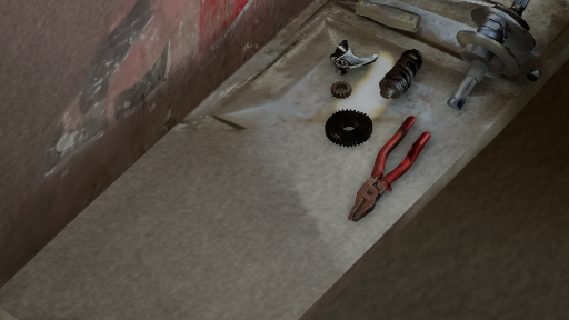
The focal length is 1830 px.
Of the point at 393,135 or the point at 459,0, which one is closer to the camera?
the point at 393,135

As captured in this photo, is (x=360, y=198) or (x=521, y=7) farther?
(x=521, y=7)

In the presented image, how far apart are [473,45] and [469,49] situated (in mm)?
10

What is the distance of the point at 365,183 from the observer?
280.3 cm

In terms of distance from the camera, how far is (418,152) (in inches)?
112.36

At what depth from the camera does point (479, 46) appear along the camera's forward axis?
9.610 feet

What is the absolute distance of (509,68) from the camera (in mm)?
2949

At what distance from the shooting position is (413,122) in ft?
9.505

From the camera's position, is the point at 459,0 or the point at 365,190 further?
the point at 459,0

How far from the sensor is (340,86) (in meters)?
2.967

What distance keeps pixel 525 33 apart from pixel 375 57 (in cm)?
24.8

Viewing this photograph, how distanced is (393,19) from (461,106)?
0.737 ft

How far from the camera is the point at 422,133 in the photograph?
113.37 inches

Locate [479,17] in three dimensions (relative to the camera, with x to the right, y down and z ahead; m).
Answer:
(0.316, -0.231, 2.969)

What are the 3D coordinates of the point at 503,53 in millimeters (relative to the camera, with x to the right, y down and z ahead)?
(349, -169, 2913)

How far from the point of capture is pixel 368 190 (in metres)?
2.795

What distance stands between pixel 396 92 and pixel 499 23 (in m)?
0.197
